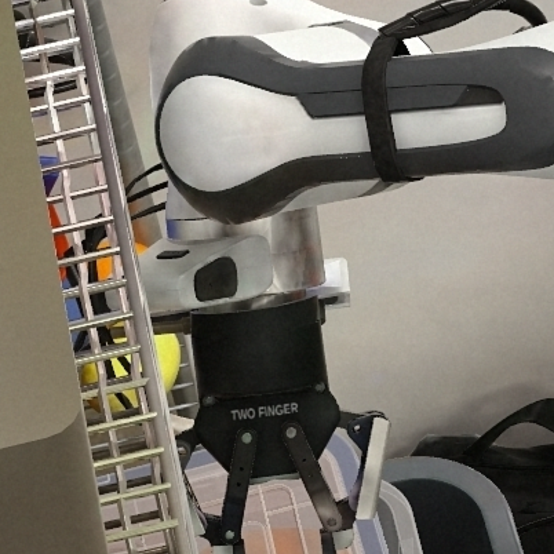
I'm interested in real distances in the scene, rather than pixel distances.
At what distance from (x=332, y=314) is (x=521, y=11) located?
1.09 m

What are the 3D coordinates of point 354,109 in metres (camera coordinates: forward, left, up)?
(1.768, -0.040, 0.085)

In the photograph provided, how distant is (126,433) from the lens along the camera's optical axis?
9.531 ft

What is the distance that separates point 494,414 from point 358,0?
518mm

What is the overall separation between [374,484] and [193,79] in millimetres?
290

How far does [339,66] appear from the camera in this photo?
177.6 cm

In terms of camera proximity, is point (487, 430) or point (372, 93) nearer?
point (372, 93)

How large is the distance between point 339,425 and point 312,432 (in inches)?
0.70

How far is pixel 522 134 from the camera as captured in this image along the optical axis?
5.652 feet

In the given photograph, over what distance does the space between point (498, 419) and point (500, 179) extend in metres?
0.30

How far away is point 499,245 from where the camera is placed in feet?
9.33

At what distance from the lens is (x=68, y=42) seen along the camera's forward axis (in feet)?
5.34

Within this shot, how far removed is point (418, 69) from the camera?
1.75 m

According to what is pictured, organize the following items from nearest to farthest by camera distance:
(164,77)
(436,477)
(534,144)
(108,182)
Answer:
(108,182), (534,144), (164,77), (436,477)

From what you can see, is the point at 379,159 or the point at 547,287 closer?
the point at 379,159

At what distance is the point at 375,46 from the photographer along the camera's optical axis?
1.77 metres

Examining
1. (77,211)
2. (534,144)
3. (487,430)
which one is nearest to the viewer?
(534,144)

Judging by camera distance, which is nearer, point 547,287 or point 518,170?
point 518,170

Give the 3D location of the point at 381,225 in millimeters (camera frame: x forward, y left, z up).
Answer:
(2800, -84, 42)

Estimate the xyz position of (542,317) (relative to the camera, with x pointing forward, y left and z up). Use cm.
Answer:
(292.0, -22.4, -3.4)

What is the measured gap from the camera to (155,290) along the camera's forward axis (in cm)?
190.6

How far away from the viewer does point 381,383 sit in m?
2.94

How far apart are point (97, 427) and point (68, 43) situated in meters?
0.24
